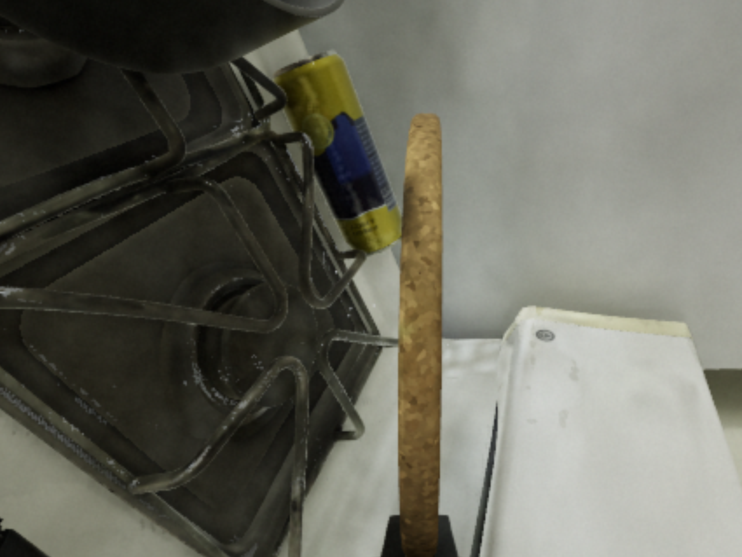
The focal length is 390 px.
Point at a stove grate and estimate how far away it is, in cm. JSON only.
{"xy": [182, 180], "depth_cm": 20.4}
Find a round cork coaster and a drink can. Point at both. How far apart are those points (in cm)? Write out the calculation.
Round cork coaster: at (418, 442), depth ~ 9.3 cm
Drink can: at (341, 185), depth ~ 30.3 cm
Gap across the image ~ 13.3 cm
Depth gap = 30.3 - 9.3 = 21.0 cm
Distance = sqrt(gap across the image**2 + depth gap**2) = sqrt(13.3**2 + 21.0**2) = 24.9 cm
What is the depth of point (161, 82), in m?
0.24
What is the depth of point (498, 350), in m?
0.43
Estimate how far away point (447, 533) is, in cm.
12.7
